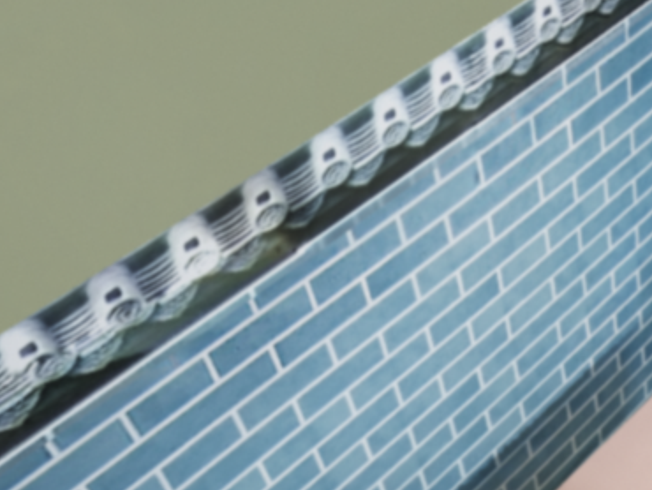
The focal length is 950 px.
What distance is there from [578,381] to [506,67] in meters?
0.551

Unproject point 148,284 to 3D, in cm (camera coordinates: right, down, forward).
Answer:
(-14.9, 3.5, 83.7)

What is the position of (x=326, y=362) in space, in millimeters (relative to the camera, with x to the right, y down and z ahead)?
(1, 125, 1010)

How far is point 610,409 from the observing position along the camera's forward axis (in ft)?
4.799

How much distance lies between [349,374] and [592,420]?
0.574 metres

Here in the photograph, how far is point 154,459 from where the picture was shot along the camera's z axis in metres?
0.909

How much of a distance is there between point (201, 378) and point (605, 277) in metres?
0.660

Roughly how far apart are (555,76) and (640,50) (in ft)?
0.571

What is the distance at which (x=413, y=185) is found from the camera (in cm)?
99.8

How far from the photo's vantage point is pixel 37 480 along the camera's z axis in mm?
837

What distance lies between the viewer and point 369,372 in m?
1.058

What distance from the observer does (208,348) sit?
90.4 centimetres

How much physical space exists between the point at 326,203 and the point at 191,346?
187mm

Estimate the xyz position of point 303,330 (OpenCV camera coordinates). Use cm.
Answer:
(-2.2, 8.7, 97.2)

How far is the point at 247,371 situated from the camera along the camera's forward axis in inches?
37.17

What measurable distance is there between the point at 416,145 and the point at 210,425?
0.349 meters

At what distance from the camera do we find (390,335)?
3.471 feet

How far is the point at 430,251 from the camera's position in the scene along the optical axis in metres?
1.051
